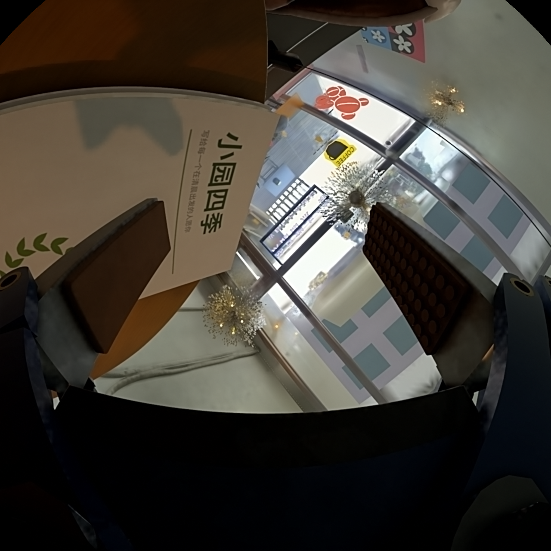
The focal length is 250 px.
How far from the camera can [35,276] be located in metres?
0.100

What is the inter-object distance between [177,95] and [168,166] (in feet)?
0.144

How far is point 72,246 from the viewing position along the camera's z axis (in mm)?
110

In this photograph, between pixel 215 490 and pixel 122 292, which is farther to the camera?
pixel 122 292

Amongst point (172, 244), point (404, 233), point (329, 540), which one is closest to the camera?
point (329, 540)

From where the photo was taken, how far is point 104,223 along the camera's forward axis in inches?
4.65

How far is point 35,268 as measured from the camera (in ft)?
0.317

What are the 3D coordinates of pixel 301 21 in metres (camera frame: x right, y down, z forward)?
(0.089, -0.870, 0.523)

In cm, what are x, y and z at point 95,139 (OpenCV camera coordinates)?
(-8.6, -6.5, 8.3)

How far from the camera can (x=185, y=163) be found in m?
0.130

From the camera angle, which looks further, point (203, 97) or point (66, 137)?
point (203, 97)

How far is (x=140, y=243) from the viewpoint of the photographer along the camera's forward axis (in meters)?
0.064

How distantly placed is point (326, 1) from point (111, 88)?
60.0 cm

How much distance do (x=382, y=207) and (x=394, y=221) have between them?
0.043 ft

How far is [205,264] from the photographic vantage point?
0.687 feet

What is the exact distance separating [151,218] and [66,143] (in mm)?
71

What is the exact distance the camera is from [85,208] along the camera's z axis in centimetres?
10.3
